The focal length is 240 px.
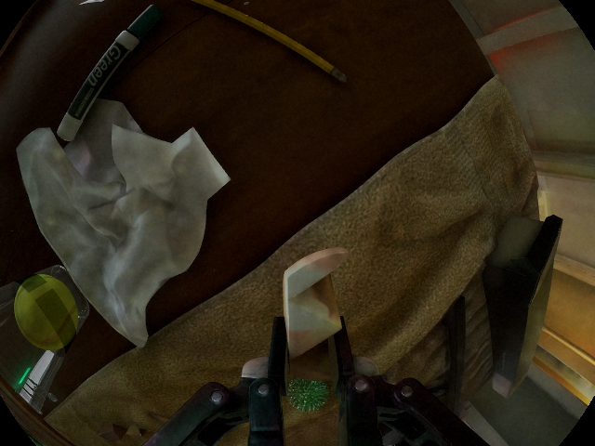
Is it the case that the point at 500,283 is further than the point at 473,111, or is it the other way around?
the point at 500,283

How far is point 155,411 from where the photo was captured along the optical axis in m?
0.178

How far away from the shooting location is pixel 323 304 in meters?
0.103

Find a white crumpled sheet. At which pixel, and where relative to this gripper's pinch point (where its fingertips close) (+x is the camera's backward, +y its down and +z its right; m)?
[102, 233], offset (-0.003, -0.051, -0.139)

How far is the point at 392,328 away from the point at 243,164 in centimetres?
19.6

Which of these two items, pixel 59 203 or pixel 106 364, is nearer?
pixel 59 203

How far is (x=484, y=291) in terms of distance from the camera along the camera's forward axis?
232 mm

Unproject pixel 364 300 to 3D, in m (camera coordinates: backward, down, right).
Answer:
(-0.175, 0.061, 0.053)

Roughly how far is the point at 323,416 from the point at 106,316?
269 mm

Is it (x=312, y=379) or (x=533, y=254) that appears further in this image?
(x=533, y=254)

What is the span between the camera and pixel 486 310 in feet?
0.804

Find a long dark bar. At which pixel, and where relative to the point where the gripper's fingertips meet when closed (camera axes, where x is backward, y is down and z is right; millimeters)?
[456,314], offset (-77, 39, 162)

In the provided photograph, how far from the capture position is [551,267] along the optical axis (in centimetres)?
17.1

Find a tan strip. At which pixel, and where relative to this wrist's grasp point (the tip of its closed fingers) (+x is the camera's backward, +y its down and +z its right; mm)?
(303,317), offset (26, -18, -3)

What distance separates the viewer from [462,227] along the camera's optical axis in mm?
188

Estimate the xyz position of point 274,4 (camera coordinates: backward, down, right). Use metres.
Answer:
(-0.131, -0.174, -0.018)

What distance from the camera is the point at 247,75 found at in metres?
0.143

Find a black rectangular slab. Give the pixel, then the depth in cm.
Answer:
(520, 249), 17.6 cm

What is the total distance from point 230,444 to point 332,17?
19.05 inches

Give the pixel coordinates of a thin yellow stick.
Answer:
[240, 15]

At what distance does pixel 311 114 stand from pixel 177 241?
12.8 centimetres

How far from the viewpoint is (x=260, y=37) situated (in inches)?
5.40

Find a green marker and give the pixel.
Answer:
(92, 81)
